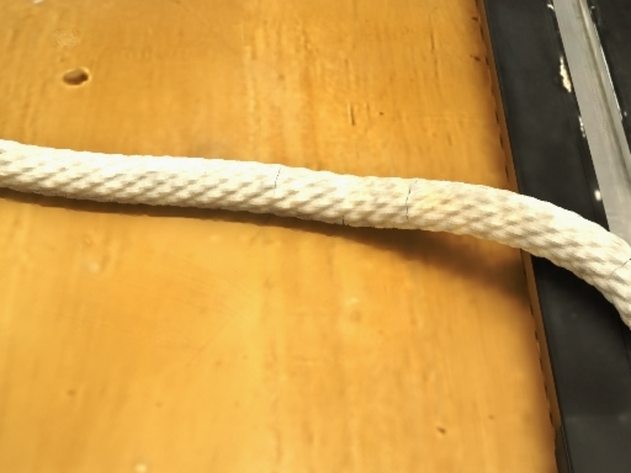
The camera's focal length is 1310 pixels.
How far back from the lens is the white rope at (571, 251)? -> 39.9 cm
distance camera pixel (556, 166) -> 44.8 cm
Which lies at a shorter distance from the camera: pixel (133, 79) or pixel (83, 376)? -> Pixel (83, 376)
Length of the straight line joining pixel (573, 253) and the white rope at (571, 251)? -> 0.1 cm
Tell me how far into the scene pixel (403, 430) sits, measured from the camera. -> 39.4 cm
